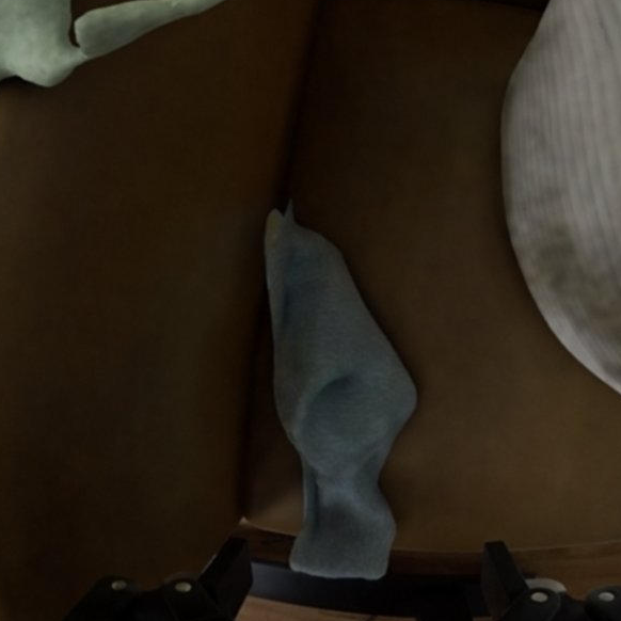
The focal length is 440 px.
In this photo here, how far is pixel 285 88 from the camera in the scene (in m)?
0.308

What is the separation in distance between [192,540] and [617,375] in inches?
10.06

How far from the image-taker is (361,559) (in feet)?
0.799

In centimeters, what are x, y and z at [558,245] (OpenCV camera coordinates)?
(12.0, -3.1, 18.9)

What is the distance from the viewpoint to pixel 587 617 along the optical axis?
0.082 metres

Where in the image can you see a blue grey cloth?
[349, 368]

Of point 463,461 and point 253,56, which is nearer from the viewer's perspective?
point 253,56

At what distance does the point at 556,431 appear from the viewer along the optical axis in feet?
0.904

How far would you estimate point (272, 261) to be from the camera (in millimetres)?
262

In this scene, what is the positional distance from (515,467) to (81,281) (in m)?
0.295

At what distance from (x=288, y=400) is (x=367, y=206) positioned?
156 mm

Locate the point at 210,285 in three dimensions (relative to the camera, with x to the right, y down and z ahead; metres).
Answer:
(-0.054, -0.013, 0.233)

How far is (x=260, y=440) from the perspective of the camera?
0.323m

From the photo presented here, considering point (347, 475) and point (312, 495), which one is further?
point (312, 495)

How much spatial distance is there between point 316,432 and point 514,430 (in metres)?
0.150

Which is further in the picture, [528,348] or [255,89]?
[528,348]

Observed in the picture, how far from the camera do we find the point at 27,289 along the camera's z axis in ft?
0.337

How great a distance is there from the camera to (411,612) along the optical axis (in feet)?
2.050
